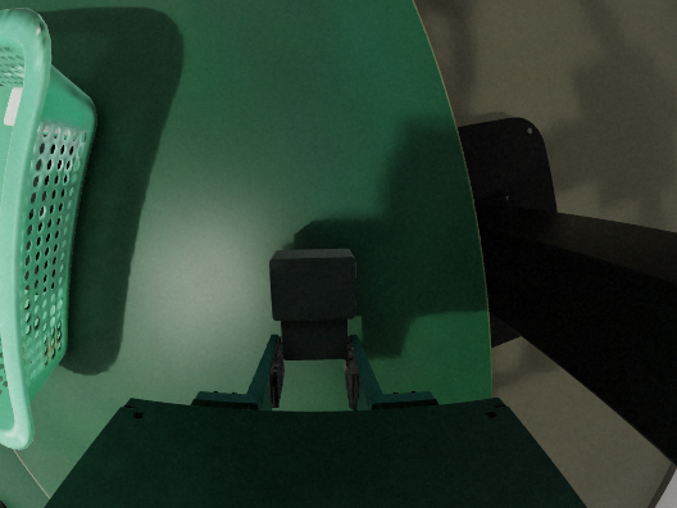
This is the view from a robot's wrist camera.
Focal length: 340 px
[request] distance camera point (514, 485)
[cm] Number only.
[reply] 7.2
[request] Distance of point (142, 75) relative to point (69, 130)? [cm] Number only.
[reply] 7.1
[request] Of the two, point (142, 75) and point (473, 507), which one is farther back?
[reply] point (142, 75)
